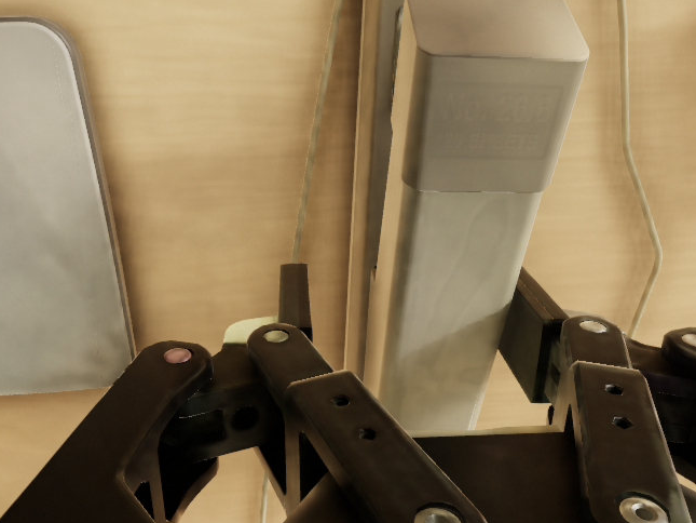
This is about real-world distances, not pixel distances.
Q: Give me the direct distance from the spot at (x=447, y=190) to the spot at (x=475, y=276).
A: 2.4 cm
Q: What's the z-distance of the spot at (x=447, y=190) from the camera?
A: 12.8 cm
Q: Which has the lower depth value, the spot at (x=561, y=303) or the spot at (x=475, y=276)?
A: the spot at (x=475, y=276)
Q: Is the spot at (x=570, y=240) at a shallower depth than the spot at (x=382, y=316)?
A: no
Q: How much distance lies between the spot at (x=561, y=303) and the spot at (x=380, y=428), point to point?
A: 13.7 cm
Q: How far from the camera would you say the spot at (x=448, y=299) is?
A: 14.5 cm
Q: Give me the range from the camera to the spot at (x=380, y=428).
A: 9.0 cm
